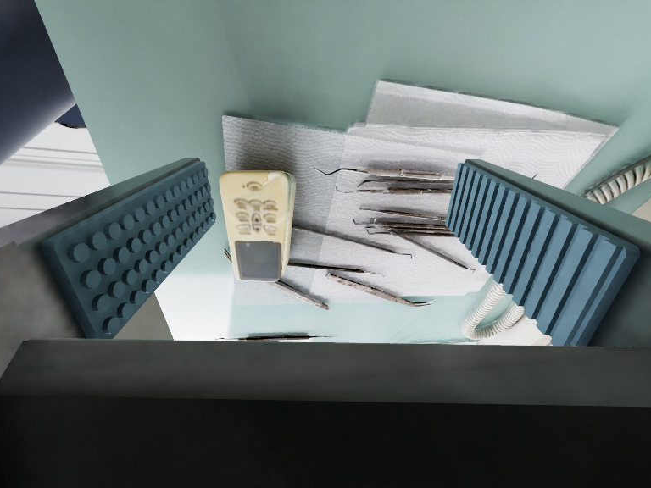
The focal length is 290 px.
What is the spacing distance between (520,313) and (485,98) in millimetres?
345

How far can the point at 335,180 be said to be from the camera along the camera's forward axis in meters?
0.23

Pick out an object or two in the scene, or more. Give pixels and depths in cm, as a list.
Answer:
- metal dental instrument (331, 236): 27.2 cm
- rusty steel tweezers (397, 299): 36.8 cm
- steel dental instrument (414, 191): 24.2 cm
- yellow remote control (253, 214): 21.5 cm

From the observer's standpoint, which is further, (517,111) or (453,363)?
(517,111)

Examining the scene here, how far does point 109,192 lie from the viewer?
0.199ft

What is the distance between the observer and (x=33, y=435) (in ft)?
0.06

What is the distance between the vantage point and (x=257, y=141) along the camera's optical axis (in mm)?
200

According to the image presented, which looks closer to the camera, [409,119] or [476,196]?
[476,196]

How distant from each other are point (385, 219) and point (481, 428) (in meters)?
0.26

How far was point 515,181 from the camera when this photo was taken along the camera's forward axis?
0.07 metres

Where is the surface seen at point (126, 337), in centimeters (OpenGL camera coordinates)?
(-91.9, -42.8, -131.7)

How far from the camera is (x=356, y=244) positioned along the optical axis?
0.28 metres

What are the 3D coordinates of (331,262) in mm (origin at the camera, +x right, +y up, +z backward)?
(6, -18, -305)

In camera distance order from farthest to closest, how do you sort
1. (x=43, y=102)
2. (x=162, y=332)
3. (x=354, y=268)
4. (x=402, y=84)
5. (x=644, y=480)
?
(x=162, y=332)
(x=43, y=102)
(x=354, y=268)
(x=402, y=84)
(x=644, y=480)

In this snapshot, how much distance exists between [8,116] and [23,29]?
13.2cm

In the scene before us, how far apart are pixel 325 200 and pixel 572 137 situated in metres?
0.20

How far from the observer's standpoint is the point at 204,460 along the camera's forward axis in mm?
16

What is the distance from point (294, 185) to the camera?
0.22 meters
